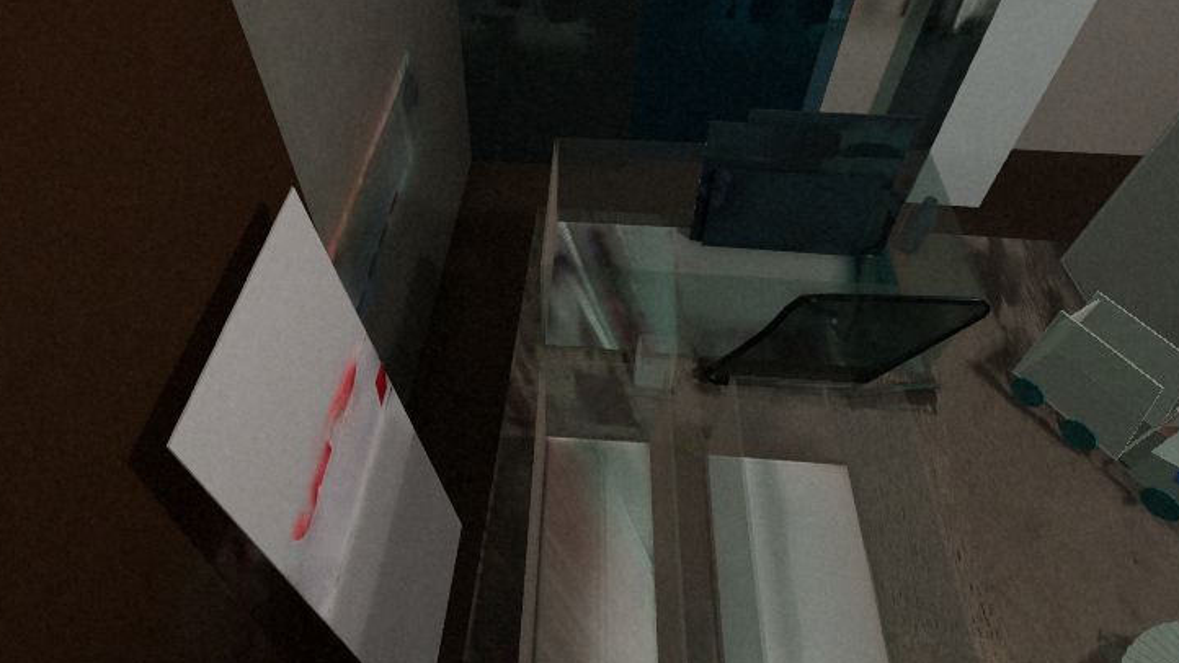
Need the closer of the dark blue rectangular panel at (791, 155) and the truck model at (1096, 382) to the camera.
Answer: The truck model
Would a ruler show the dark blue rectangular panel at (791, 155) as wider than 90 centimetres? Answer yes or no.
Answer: No
